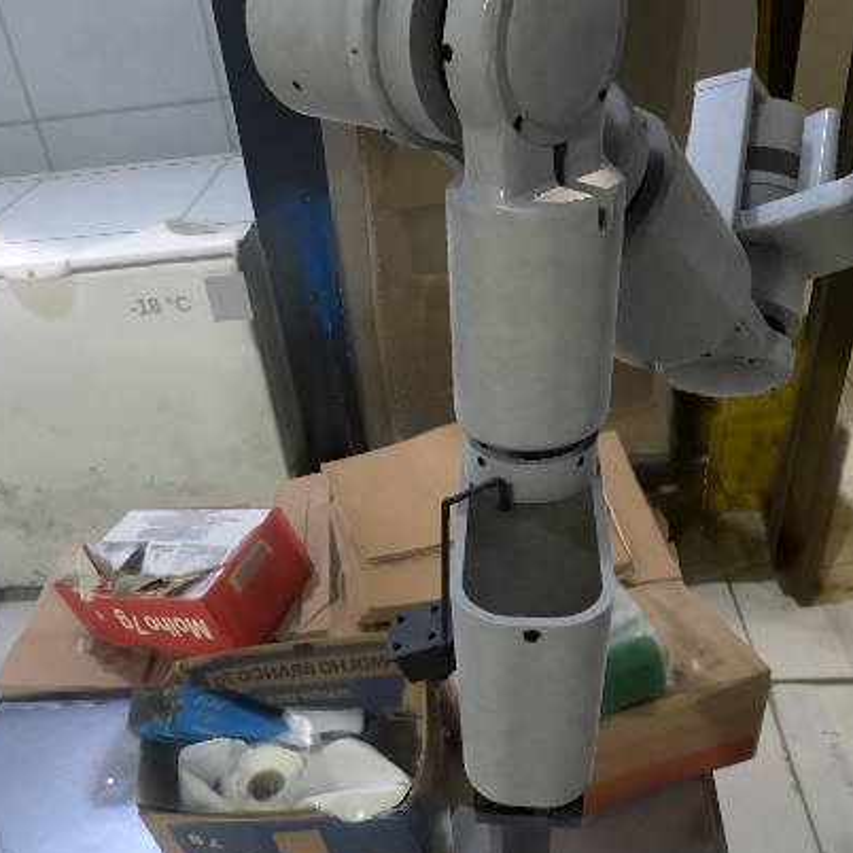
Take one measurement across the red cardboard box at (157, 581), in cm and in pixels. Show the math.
Physical size ≈ 25.3 cm
Endpoints: (53, 584), (307, 579)
Apparent size = √((307 - 53)² + (584 - 579)²) = 254 px
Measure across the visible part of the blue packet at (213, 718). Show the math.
Physical size ≈ 13.1 cm
Endpoints: (129, 709), (290, 727)
Apparent size = √((290 - 129)² + (727 - 709)²) = 162 px
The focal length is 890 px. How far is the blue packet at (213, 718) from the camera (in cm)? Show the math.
Distance from the camera = focal length × physical size / apparent size = 890 × 13.1 / 162 = 72.0 cm
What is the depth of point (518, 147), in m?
0.236
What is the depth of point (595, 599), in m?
0.258
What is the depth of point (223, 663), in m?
0.747
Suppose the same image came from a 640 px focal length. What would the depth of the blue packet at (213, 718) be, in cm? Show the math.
Distance from the camera = focal length × physical size / apparent size = 640 × 13.1 / 162 = 51.8 cm
